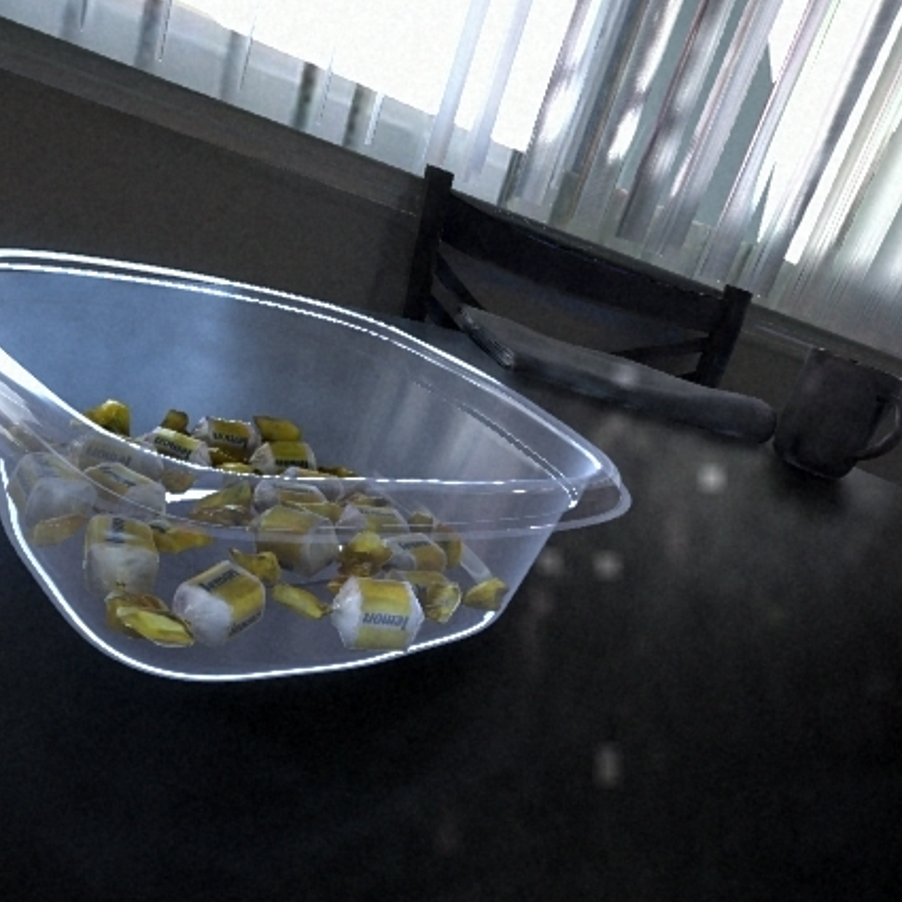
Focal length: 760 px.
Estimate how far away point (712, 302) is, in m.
0.98
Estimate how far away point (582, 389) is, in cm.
67.0
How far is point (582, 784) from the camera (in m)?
0.18
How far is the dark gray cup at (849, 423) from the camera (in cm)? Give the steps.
Actual span ≈ 10.6 cm
Edges: (787, 398), (899, 443)
Apparent span = √((899 − 787)² + (443 − 398)²) = 121 px
Depth = focal length × actual span ÷ apparent span = 760 × 10.6 ÷ 121 = 66.6 cm
